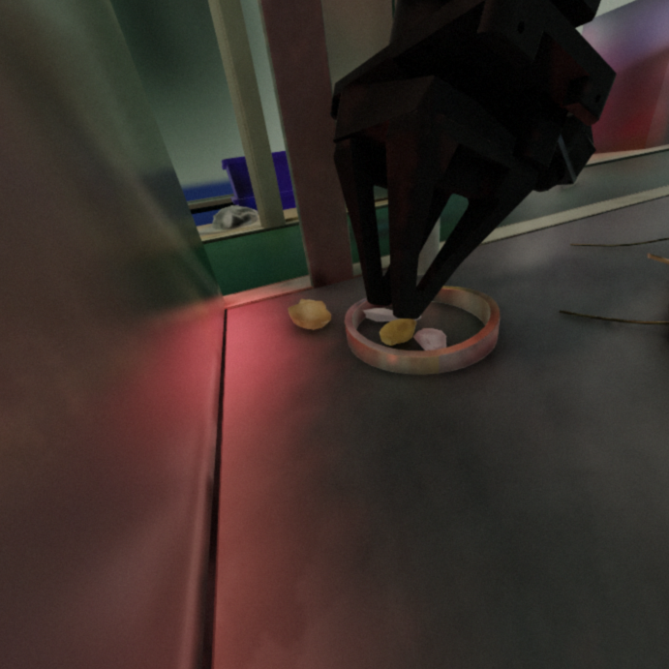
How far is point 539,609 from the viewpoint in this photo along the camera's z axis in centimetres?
6.4

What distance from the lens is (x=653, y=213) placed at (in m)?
0.308

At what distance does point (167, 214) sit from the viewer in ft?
0.519

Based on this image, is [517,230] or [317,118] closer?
[317,118]

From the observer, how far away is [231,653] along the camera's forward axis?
6.9cm

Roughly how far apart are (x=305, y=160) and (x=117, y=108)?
0.122m

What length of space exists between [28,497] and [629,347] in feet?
0.646

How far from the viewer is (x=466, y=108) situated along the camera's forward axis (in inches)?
3.80

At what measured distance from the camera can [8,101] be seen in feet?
0.194

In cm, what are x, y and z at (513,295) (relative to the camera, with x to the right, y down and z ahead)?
(11.9, -2.6, 19.4)

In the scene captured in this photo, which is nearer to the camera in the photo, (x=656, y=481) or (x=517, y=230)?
(x=656, y=481)

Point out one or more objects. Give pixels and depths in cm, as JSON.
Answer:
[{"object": "round ring", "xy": [360, 344], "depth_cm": 15.2}]

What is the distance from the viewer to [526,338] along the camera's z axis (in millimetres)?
151

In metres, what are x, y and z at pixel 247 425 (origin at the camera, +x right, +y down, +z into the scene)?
(-0.036, 0.038, 0.131)

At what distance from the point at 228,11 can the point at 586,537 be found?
0.722 meters

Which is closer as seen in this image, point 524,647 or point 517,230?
point 524,647

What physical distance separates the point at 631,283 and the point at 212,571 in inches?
10.31

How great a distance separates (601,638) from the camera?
0.194 feet
